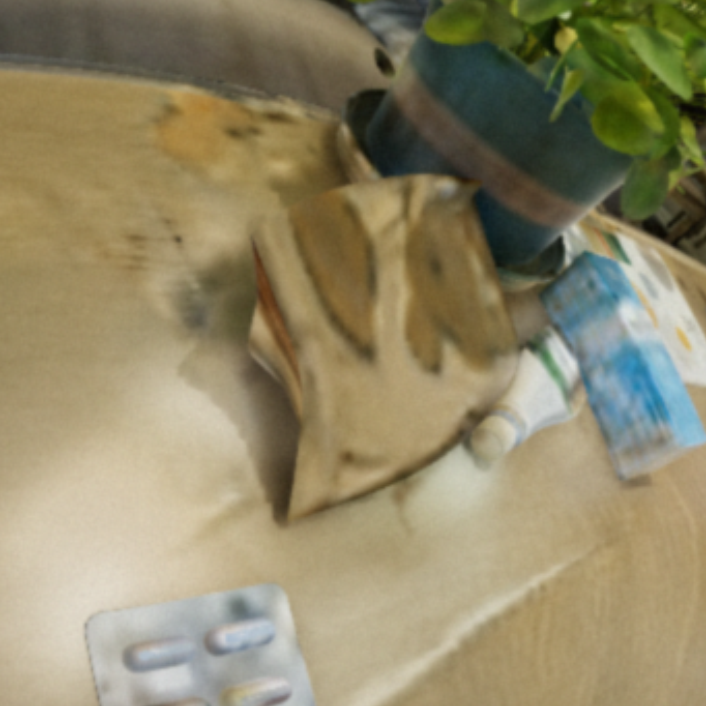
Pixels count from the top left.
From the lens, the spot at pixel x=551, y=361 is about 27.3cm away.
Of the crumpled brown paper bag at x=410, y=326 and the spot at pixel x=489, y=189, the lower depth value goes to the crumpled brown paper bag at x=410, y=326.
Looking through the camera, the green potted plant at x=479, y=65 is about 22.5cm away.
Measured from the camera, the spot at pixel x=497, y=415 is 22.1cm away.
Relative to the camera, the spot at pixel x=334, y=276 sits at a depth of 18.0cm.
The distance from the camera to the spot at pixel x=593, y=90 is 17.3cm.
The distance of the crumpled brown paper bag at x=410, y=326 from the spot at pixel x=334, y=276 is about 4.7cm.
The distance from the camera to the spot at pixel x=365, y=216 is 20.1cm.
